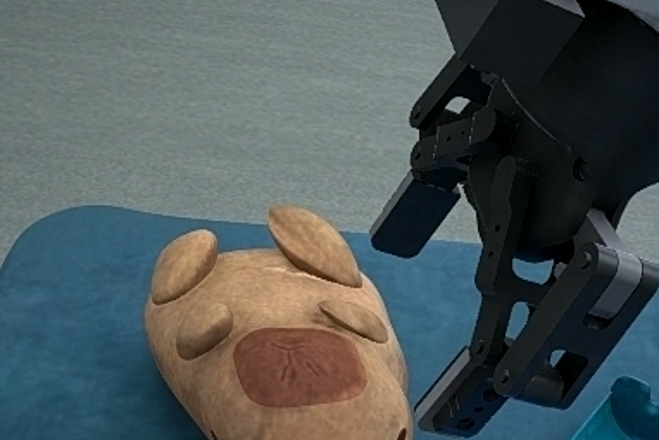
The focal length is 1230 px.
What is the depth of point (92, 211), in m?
0.952
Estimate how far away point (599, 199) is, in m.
0.383
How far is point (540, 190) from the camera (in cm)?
39.7
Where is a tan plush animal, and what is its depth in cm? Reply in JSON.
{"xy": [309, 342], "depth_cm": 65.7}
